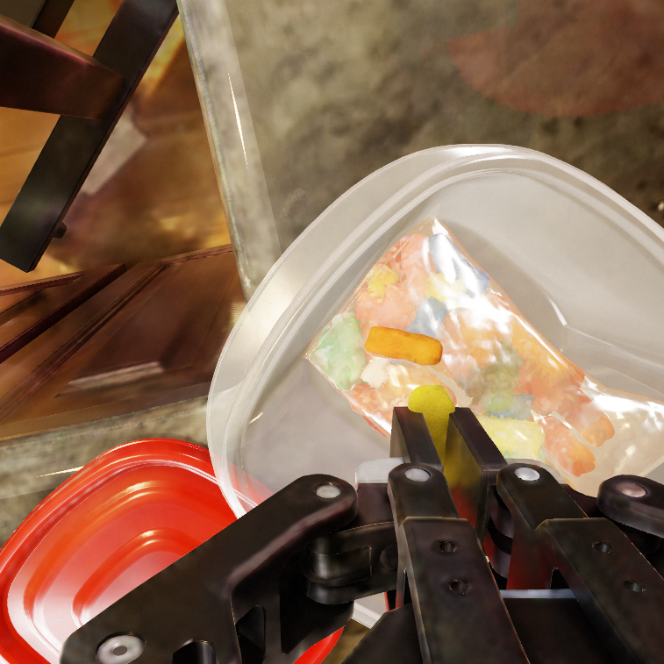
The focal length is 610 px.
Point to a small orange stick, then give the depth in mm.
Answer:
[387,347], 233 mm

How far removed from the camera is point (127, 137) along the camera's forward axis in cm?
110.1

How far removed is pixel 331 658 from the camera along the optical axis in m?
0.322

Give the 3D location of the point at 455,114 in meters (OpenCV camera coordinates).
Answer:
(0.050, -0.088, 0.249)

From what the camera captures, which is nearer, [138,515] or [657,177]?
[657,177]

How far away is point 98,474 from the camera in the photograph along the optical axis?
0.891ft

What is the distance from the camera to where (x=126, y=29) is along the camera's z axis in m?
0.935

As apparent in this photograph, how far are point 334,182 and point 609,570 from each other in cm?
19.5

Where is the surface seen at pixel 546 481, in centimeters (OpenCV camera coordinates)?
(4.2, 3.0, 12.0)

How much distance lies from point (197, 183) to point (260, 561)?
1106mm

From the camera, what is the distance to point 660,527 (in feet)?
0.361

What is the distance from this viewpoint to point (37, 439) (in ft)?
0.961

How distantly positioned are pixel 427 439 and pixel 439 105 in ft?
0.517

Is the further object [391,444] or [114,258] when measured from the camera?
[114,258]

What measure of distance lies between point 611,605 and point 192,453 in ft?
0.718

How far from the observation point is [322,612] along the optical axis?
0.382 ft

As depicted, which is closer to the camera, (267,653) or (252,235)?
(267,653)

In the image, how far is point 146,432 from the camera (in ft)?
0.939
